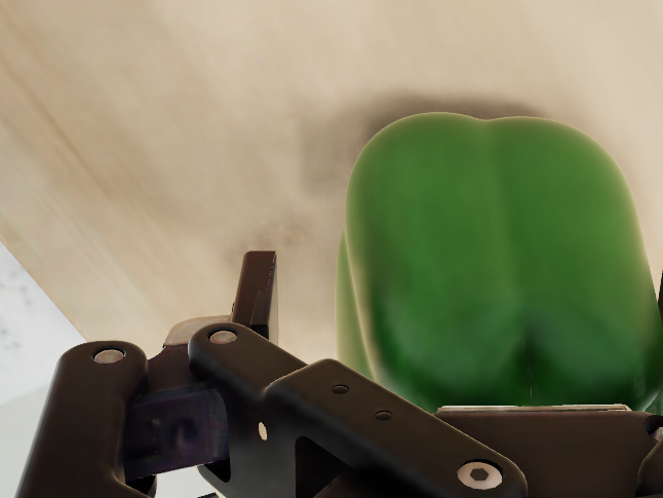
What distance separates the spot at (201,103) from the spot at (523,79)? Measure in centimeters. About 7.8 cm.
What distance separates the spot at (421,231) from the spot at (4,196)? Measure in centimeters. About 11.6 cm.
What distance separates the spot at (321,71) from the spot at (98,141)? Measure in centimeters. About 5.8 cm.
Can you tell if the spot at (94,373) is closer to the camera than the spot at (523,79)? Yes.
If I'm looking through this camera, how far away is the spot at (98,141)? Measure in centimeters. About 22.4 cm.
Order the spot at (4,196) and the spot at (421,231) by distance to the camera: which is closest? The spot at (421,231).
